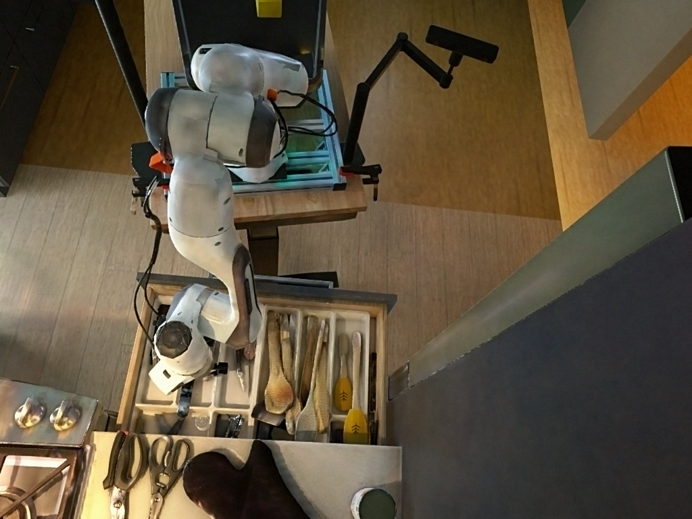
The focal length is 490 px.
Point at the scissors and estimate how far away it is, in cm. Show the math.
Location: (120, 476)
Endpoints: (108, 471), (138, 479)
Size in pixels = sqrt((138 - 108)**2 + (479 - 471)**2) = 31 px
True size ~ 6.4 cm
Distance = focal length * true size / size in pixels = 490 * 6.4 / 31 = 101.2 cm
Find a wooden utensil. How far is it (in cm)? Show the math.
Location: (322, 413)
Endpoints: (321, 341), (321, 434)
Size in pixels = 434 - 341 = 93 px
True size ~ 23.6 cm
Distance = focal length * true size / size in pixels = 490 * 23.6 / 93 = 124.3 cm
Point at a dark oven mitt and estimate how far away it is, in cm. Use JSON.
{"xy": [243, 485], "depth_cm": 99.1}
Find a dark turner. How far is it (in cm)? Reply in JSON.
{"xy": [264, 415], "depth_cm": 116.7}
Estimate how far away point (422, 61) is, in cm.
127.6
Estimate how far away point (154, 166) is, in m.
0.831
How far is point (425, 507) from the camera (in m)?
0.884
